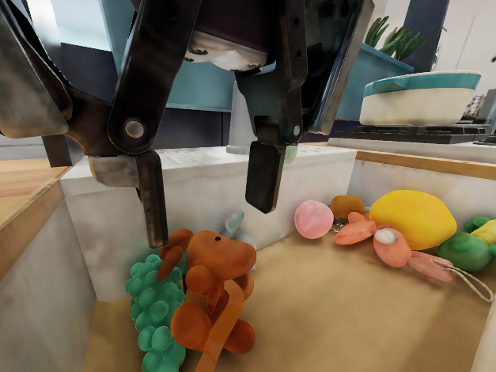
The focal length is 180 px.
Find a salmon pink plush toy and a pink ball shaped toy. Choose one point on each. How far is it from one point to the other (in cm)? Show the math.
Salmon pink plush toy: pixel (388, 238), depth ≈ 15.8 cm
Pink ball shaped toy: pixel (312, 225), depth ≈ 19.3 cm
Gap across the image ≈ 5.2 cm
Depth gap = 19.3 − 15.8 = 3.5 cm
Distance = √(gap across the image² + depth gap²) = √(5.2² + 3.5²) = 6.3 cm
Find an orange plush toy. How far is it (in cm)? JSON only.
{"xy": [215, 285], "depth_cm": 9.4}
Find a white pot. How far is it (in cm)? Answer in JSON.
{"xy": [433, 107], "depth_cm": 22.7}
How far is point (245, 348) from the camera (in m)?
0.09
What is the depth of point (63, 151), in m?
0.12
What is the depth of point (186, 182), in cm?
14.0
